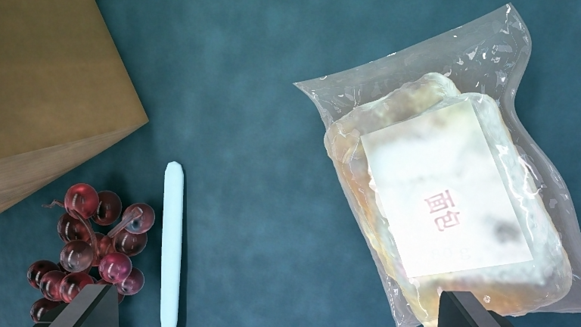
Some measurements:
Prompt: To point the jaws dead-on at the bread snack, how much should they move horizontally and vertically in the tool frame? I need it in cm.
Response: 7.4 cm right, 3.4 cm up.

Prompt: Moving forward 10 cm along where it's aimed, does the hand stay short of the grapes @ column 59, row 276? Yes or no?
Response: Yes.

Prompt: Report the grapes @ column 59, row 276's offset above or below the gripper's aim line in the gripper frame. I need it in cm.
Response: 5.9 cm down.

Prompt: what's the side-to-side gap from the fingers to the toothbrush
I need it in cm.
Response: 6.8 cm left.

